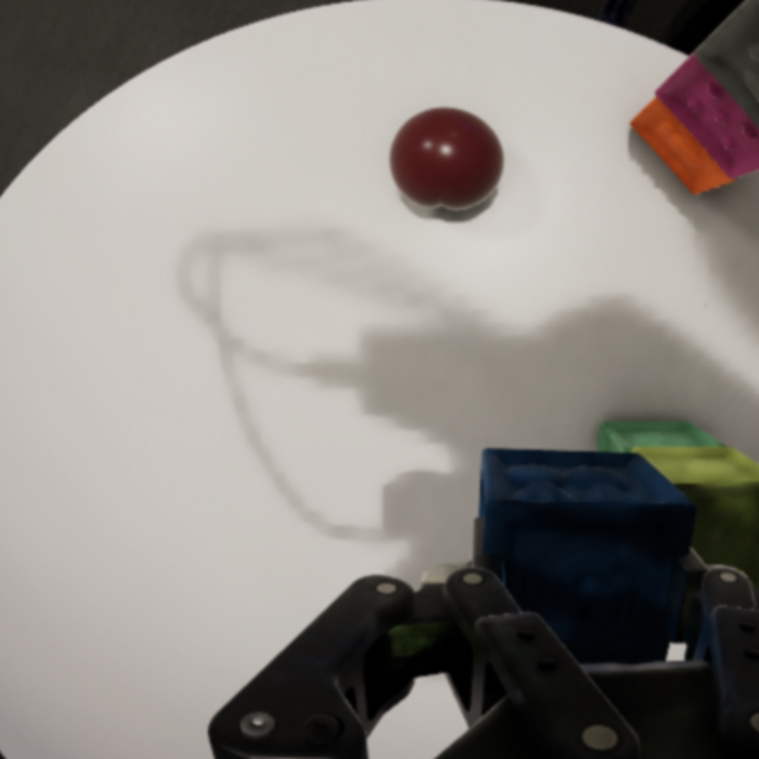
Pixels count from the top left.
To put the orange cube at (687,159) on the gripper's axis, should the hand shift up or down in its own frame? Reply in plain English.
In the gripper frame, pointing straight at the orange cube at (687,159) requires the gripper to move up.
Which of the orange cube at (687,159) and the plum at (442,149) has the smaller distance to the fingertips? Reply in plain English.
In the comparison of the orange cube at (687,159) and the plum at (442,149), the gripper's nearest is the plum.
